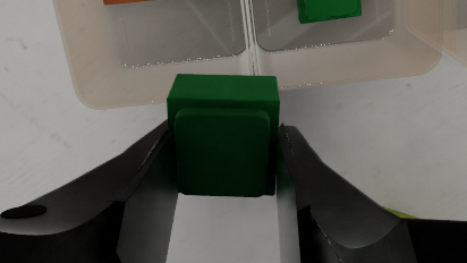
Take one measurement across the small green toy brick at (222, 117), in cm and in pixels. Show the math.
Physical span ≈ 3.6 cm
Edge pixels: (221, 195), (224, 74)
Span in pixels = √((224 - 221)² + (195 - 74)²) = 121 px
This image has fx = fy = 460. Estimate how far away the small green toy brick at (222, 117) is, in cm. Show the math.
Depth = focal length × physical span / span in pixels = 460 × 3.6 / 121 = 13.7 cm
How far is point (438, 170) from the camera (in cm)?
28.2
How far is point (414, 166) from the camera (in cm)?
28.2
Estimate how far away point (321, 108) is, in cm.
27.1
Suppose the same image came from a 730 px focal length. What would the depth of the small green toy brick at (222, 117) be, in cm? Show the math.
Depth = focal length × physical span / span in pixels = 730 × 3.6 / 121 = 21.7 cm
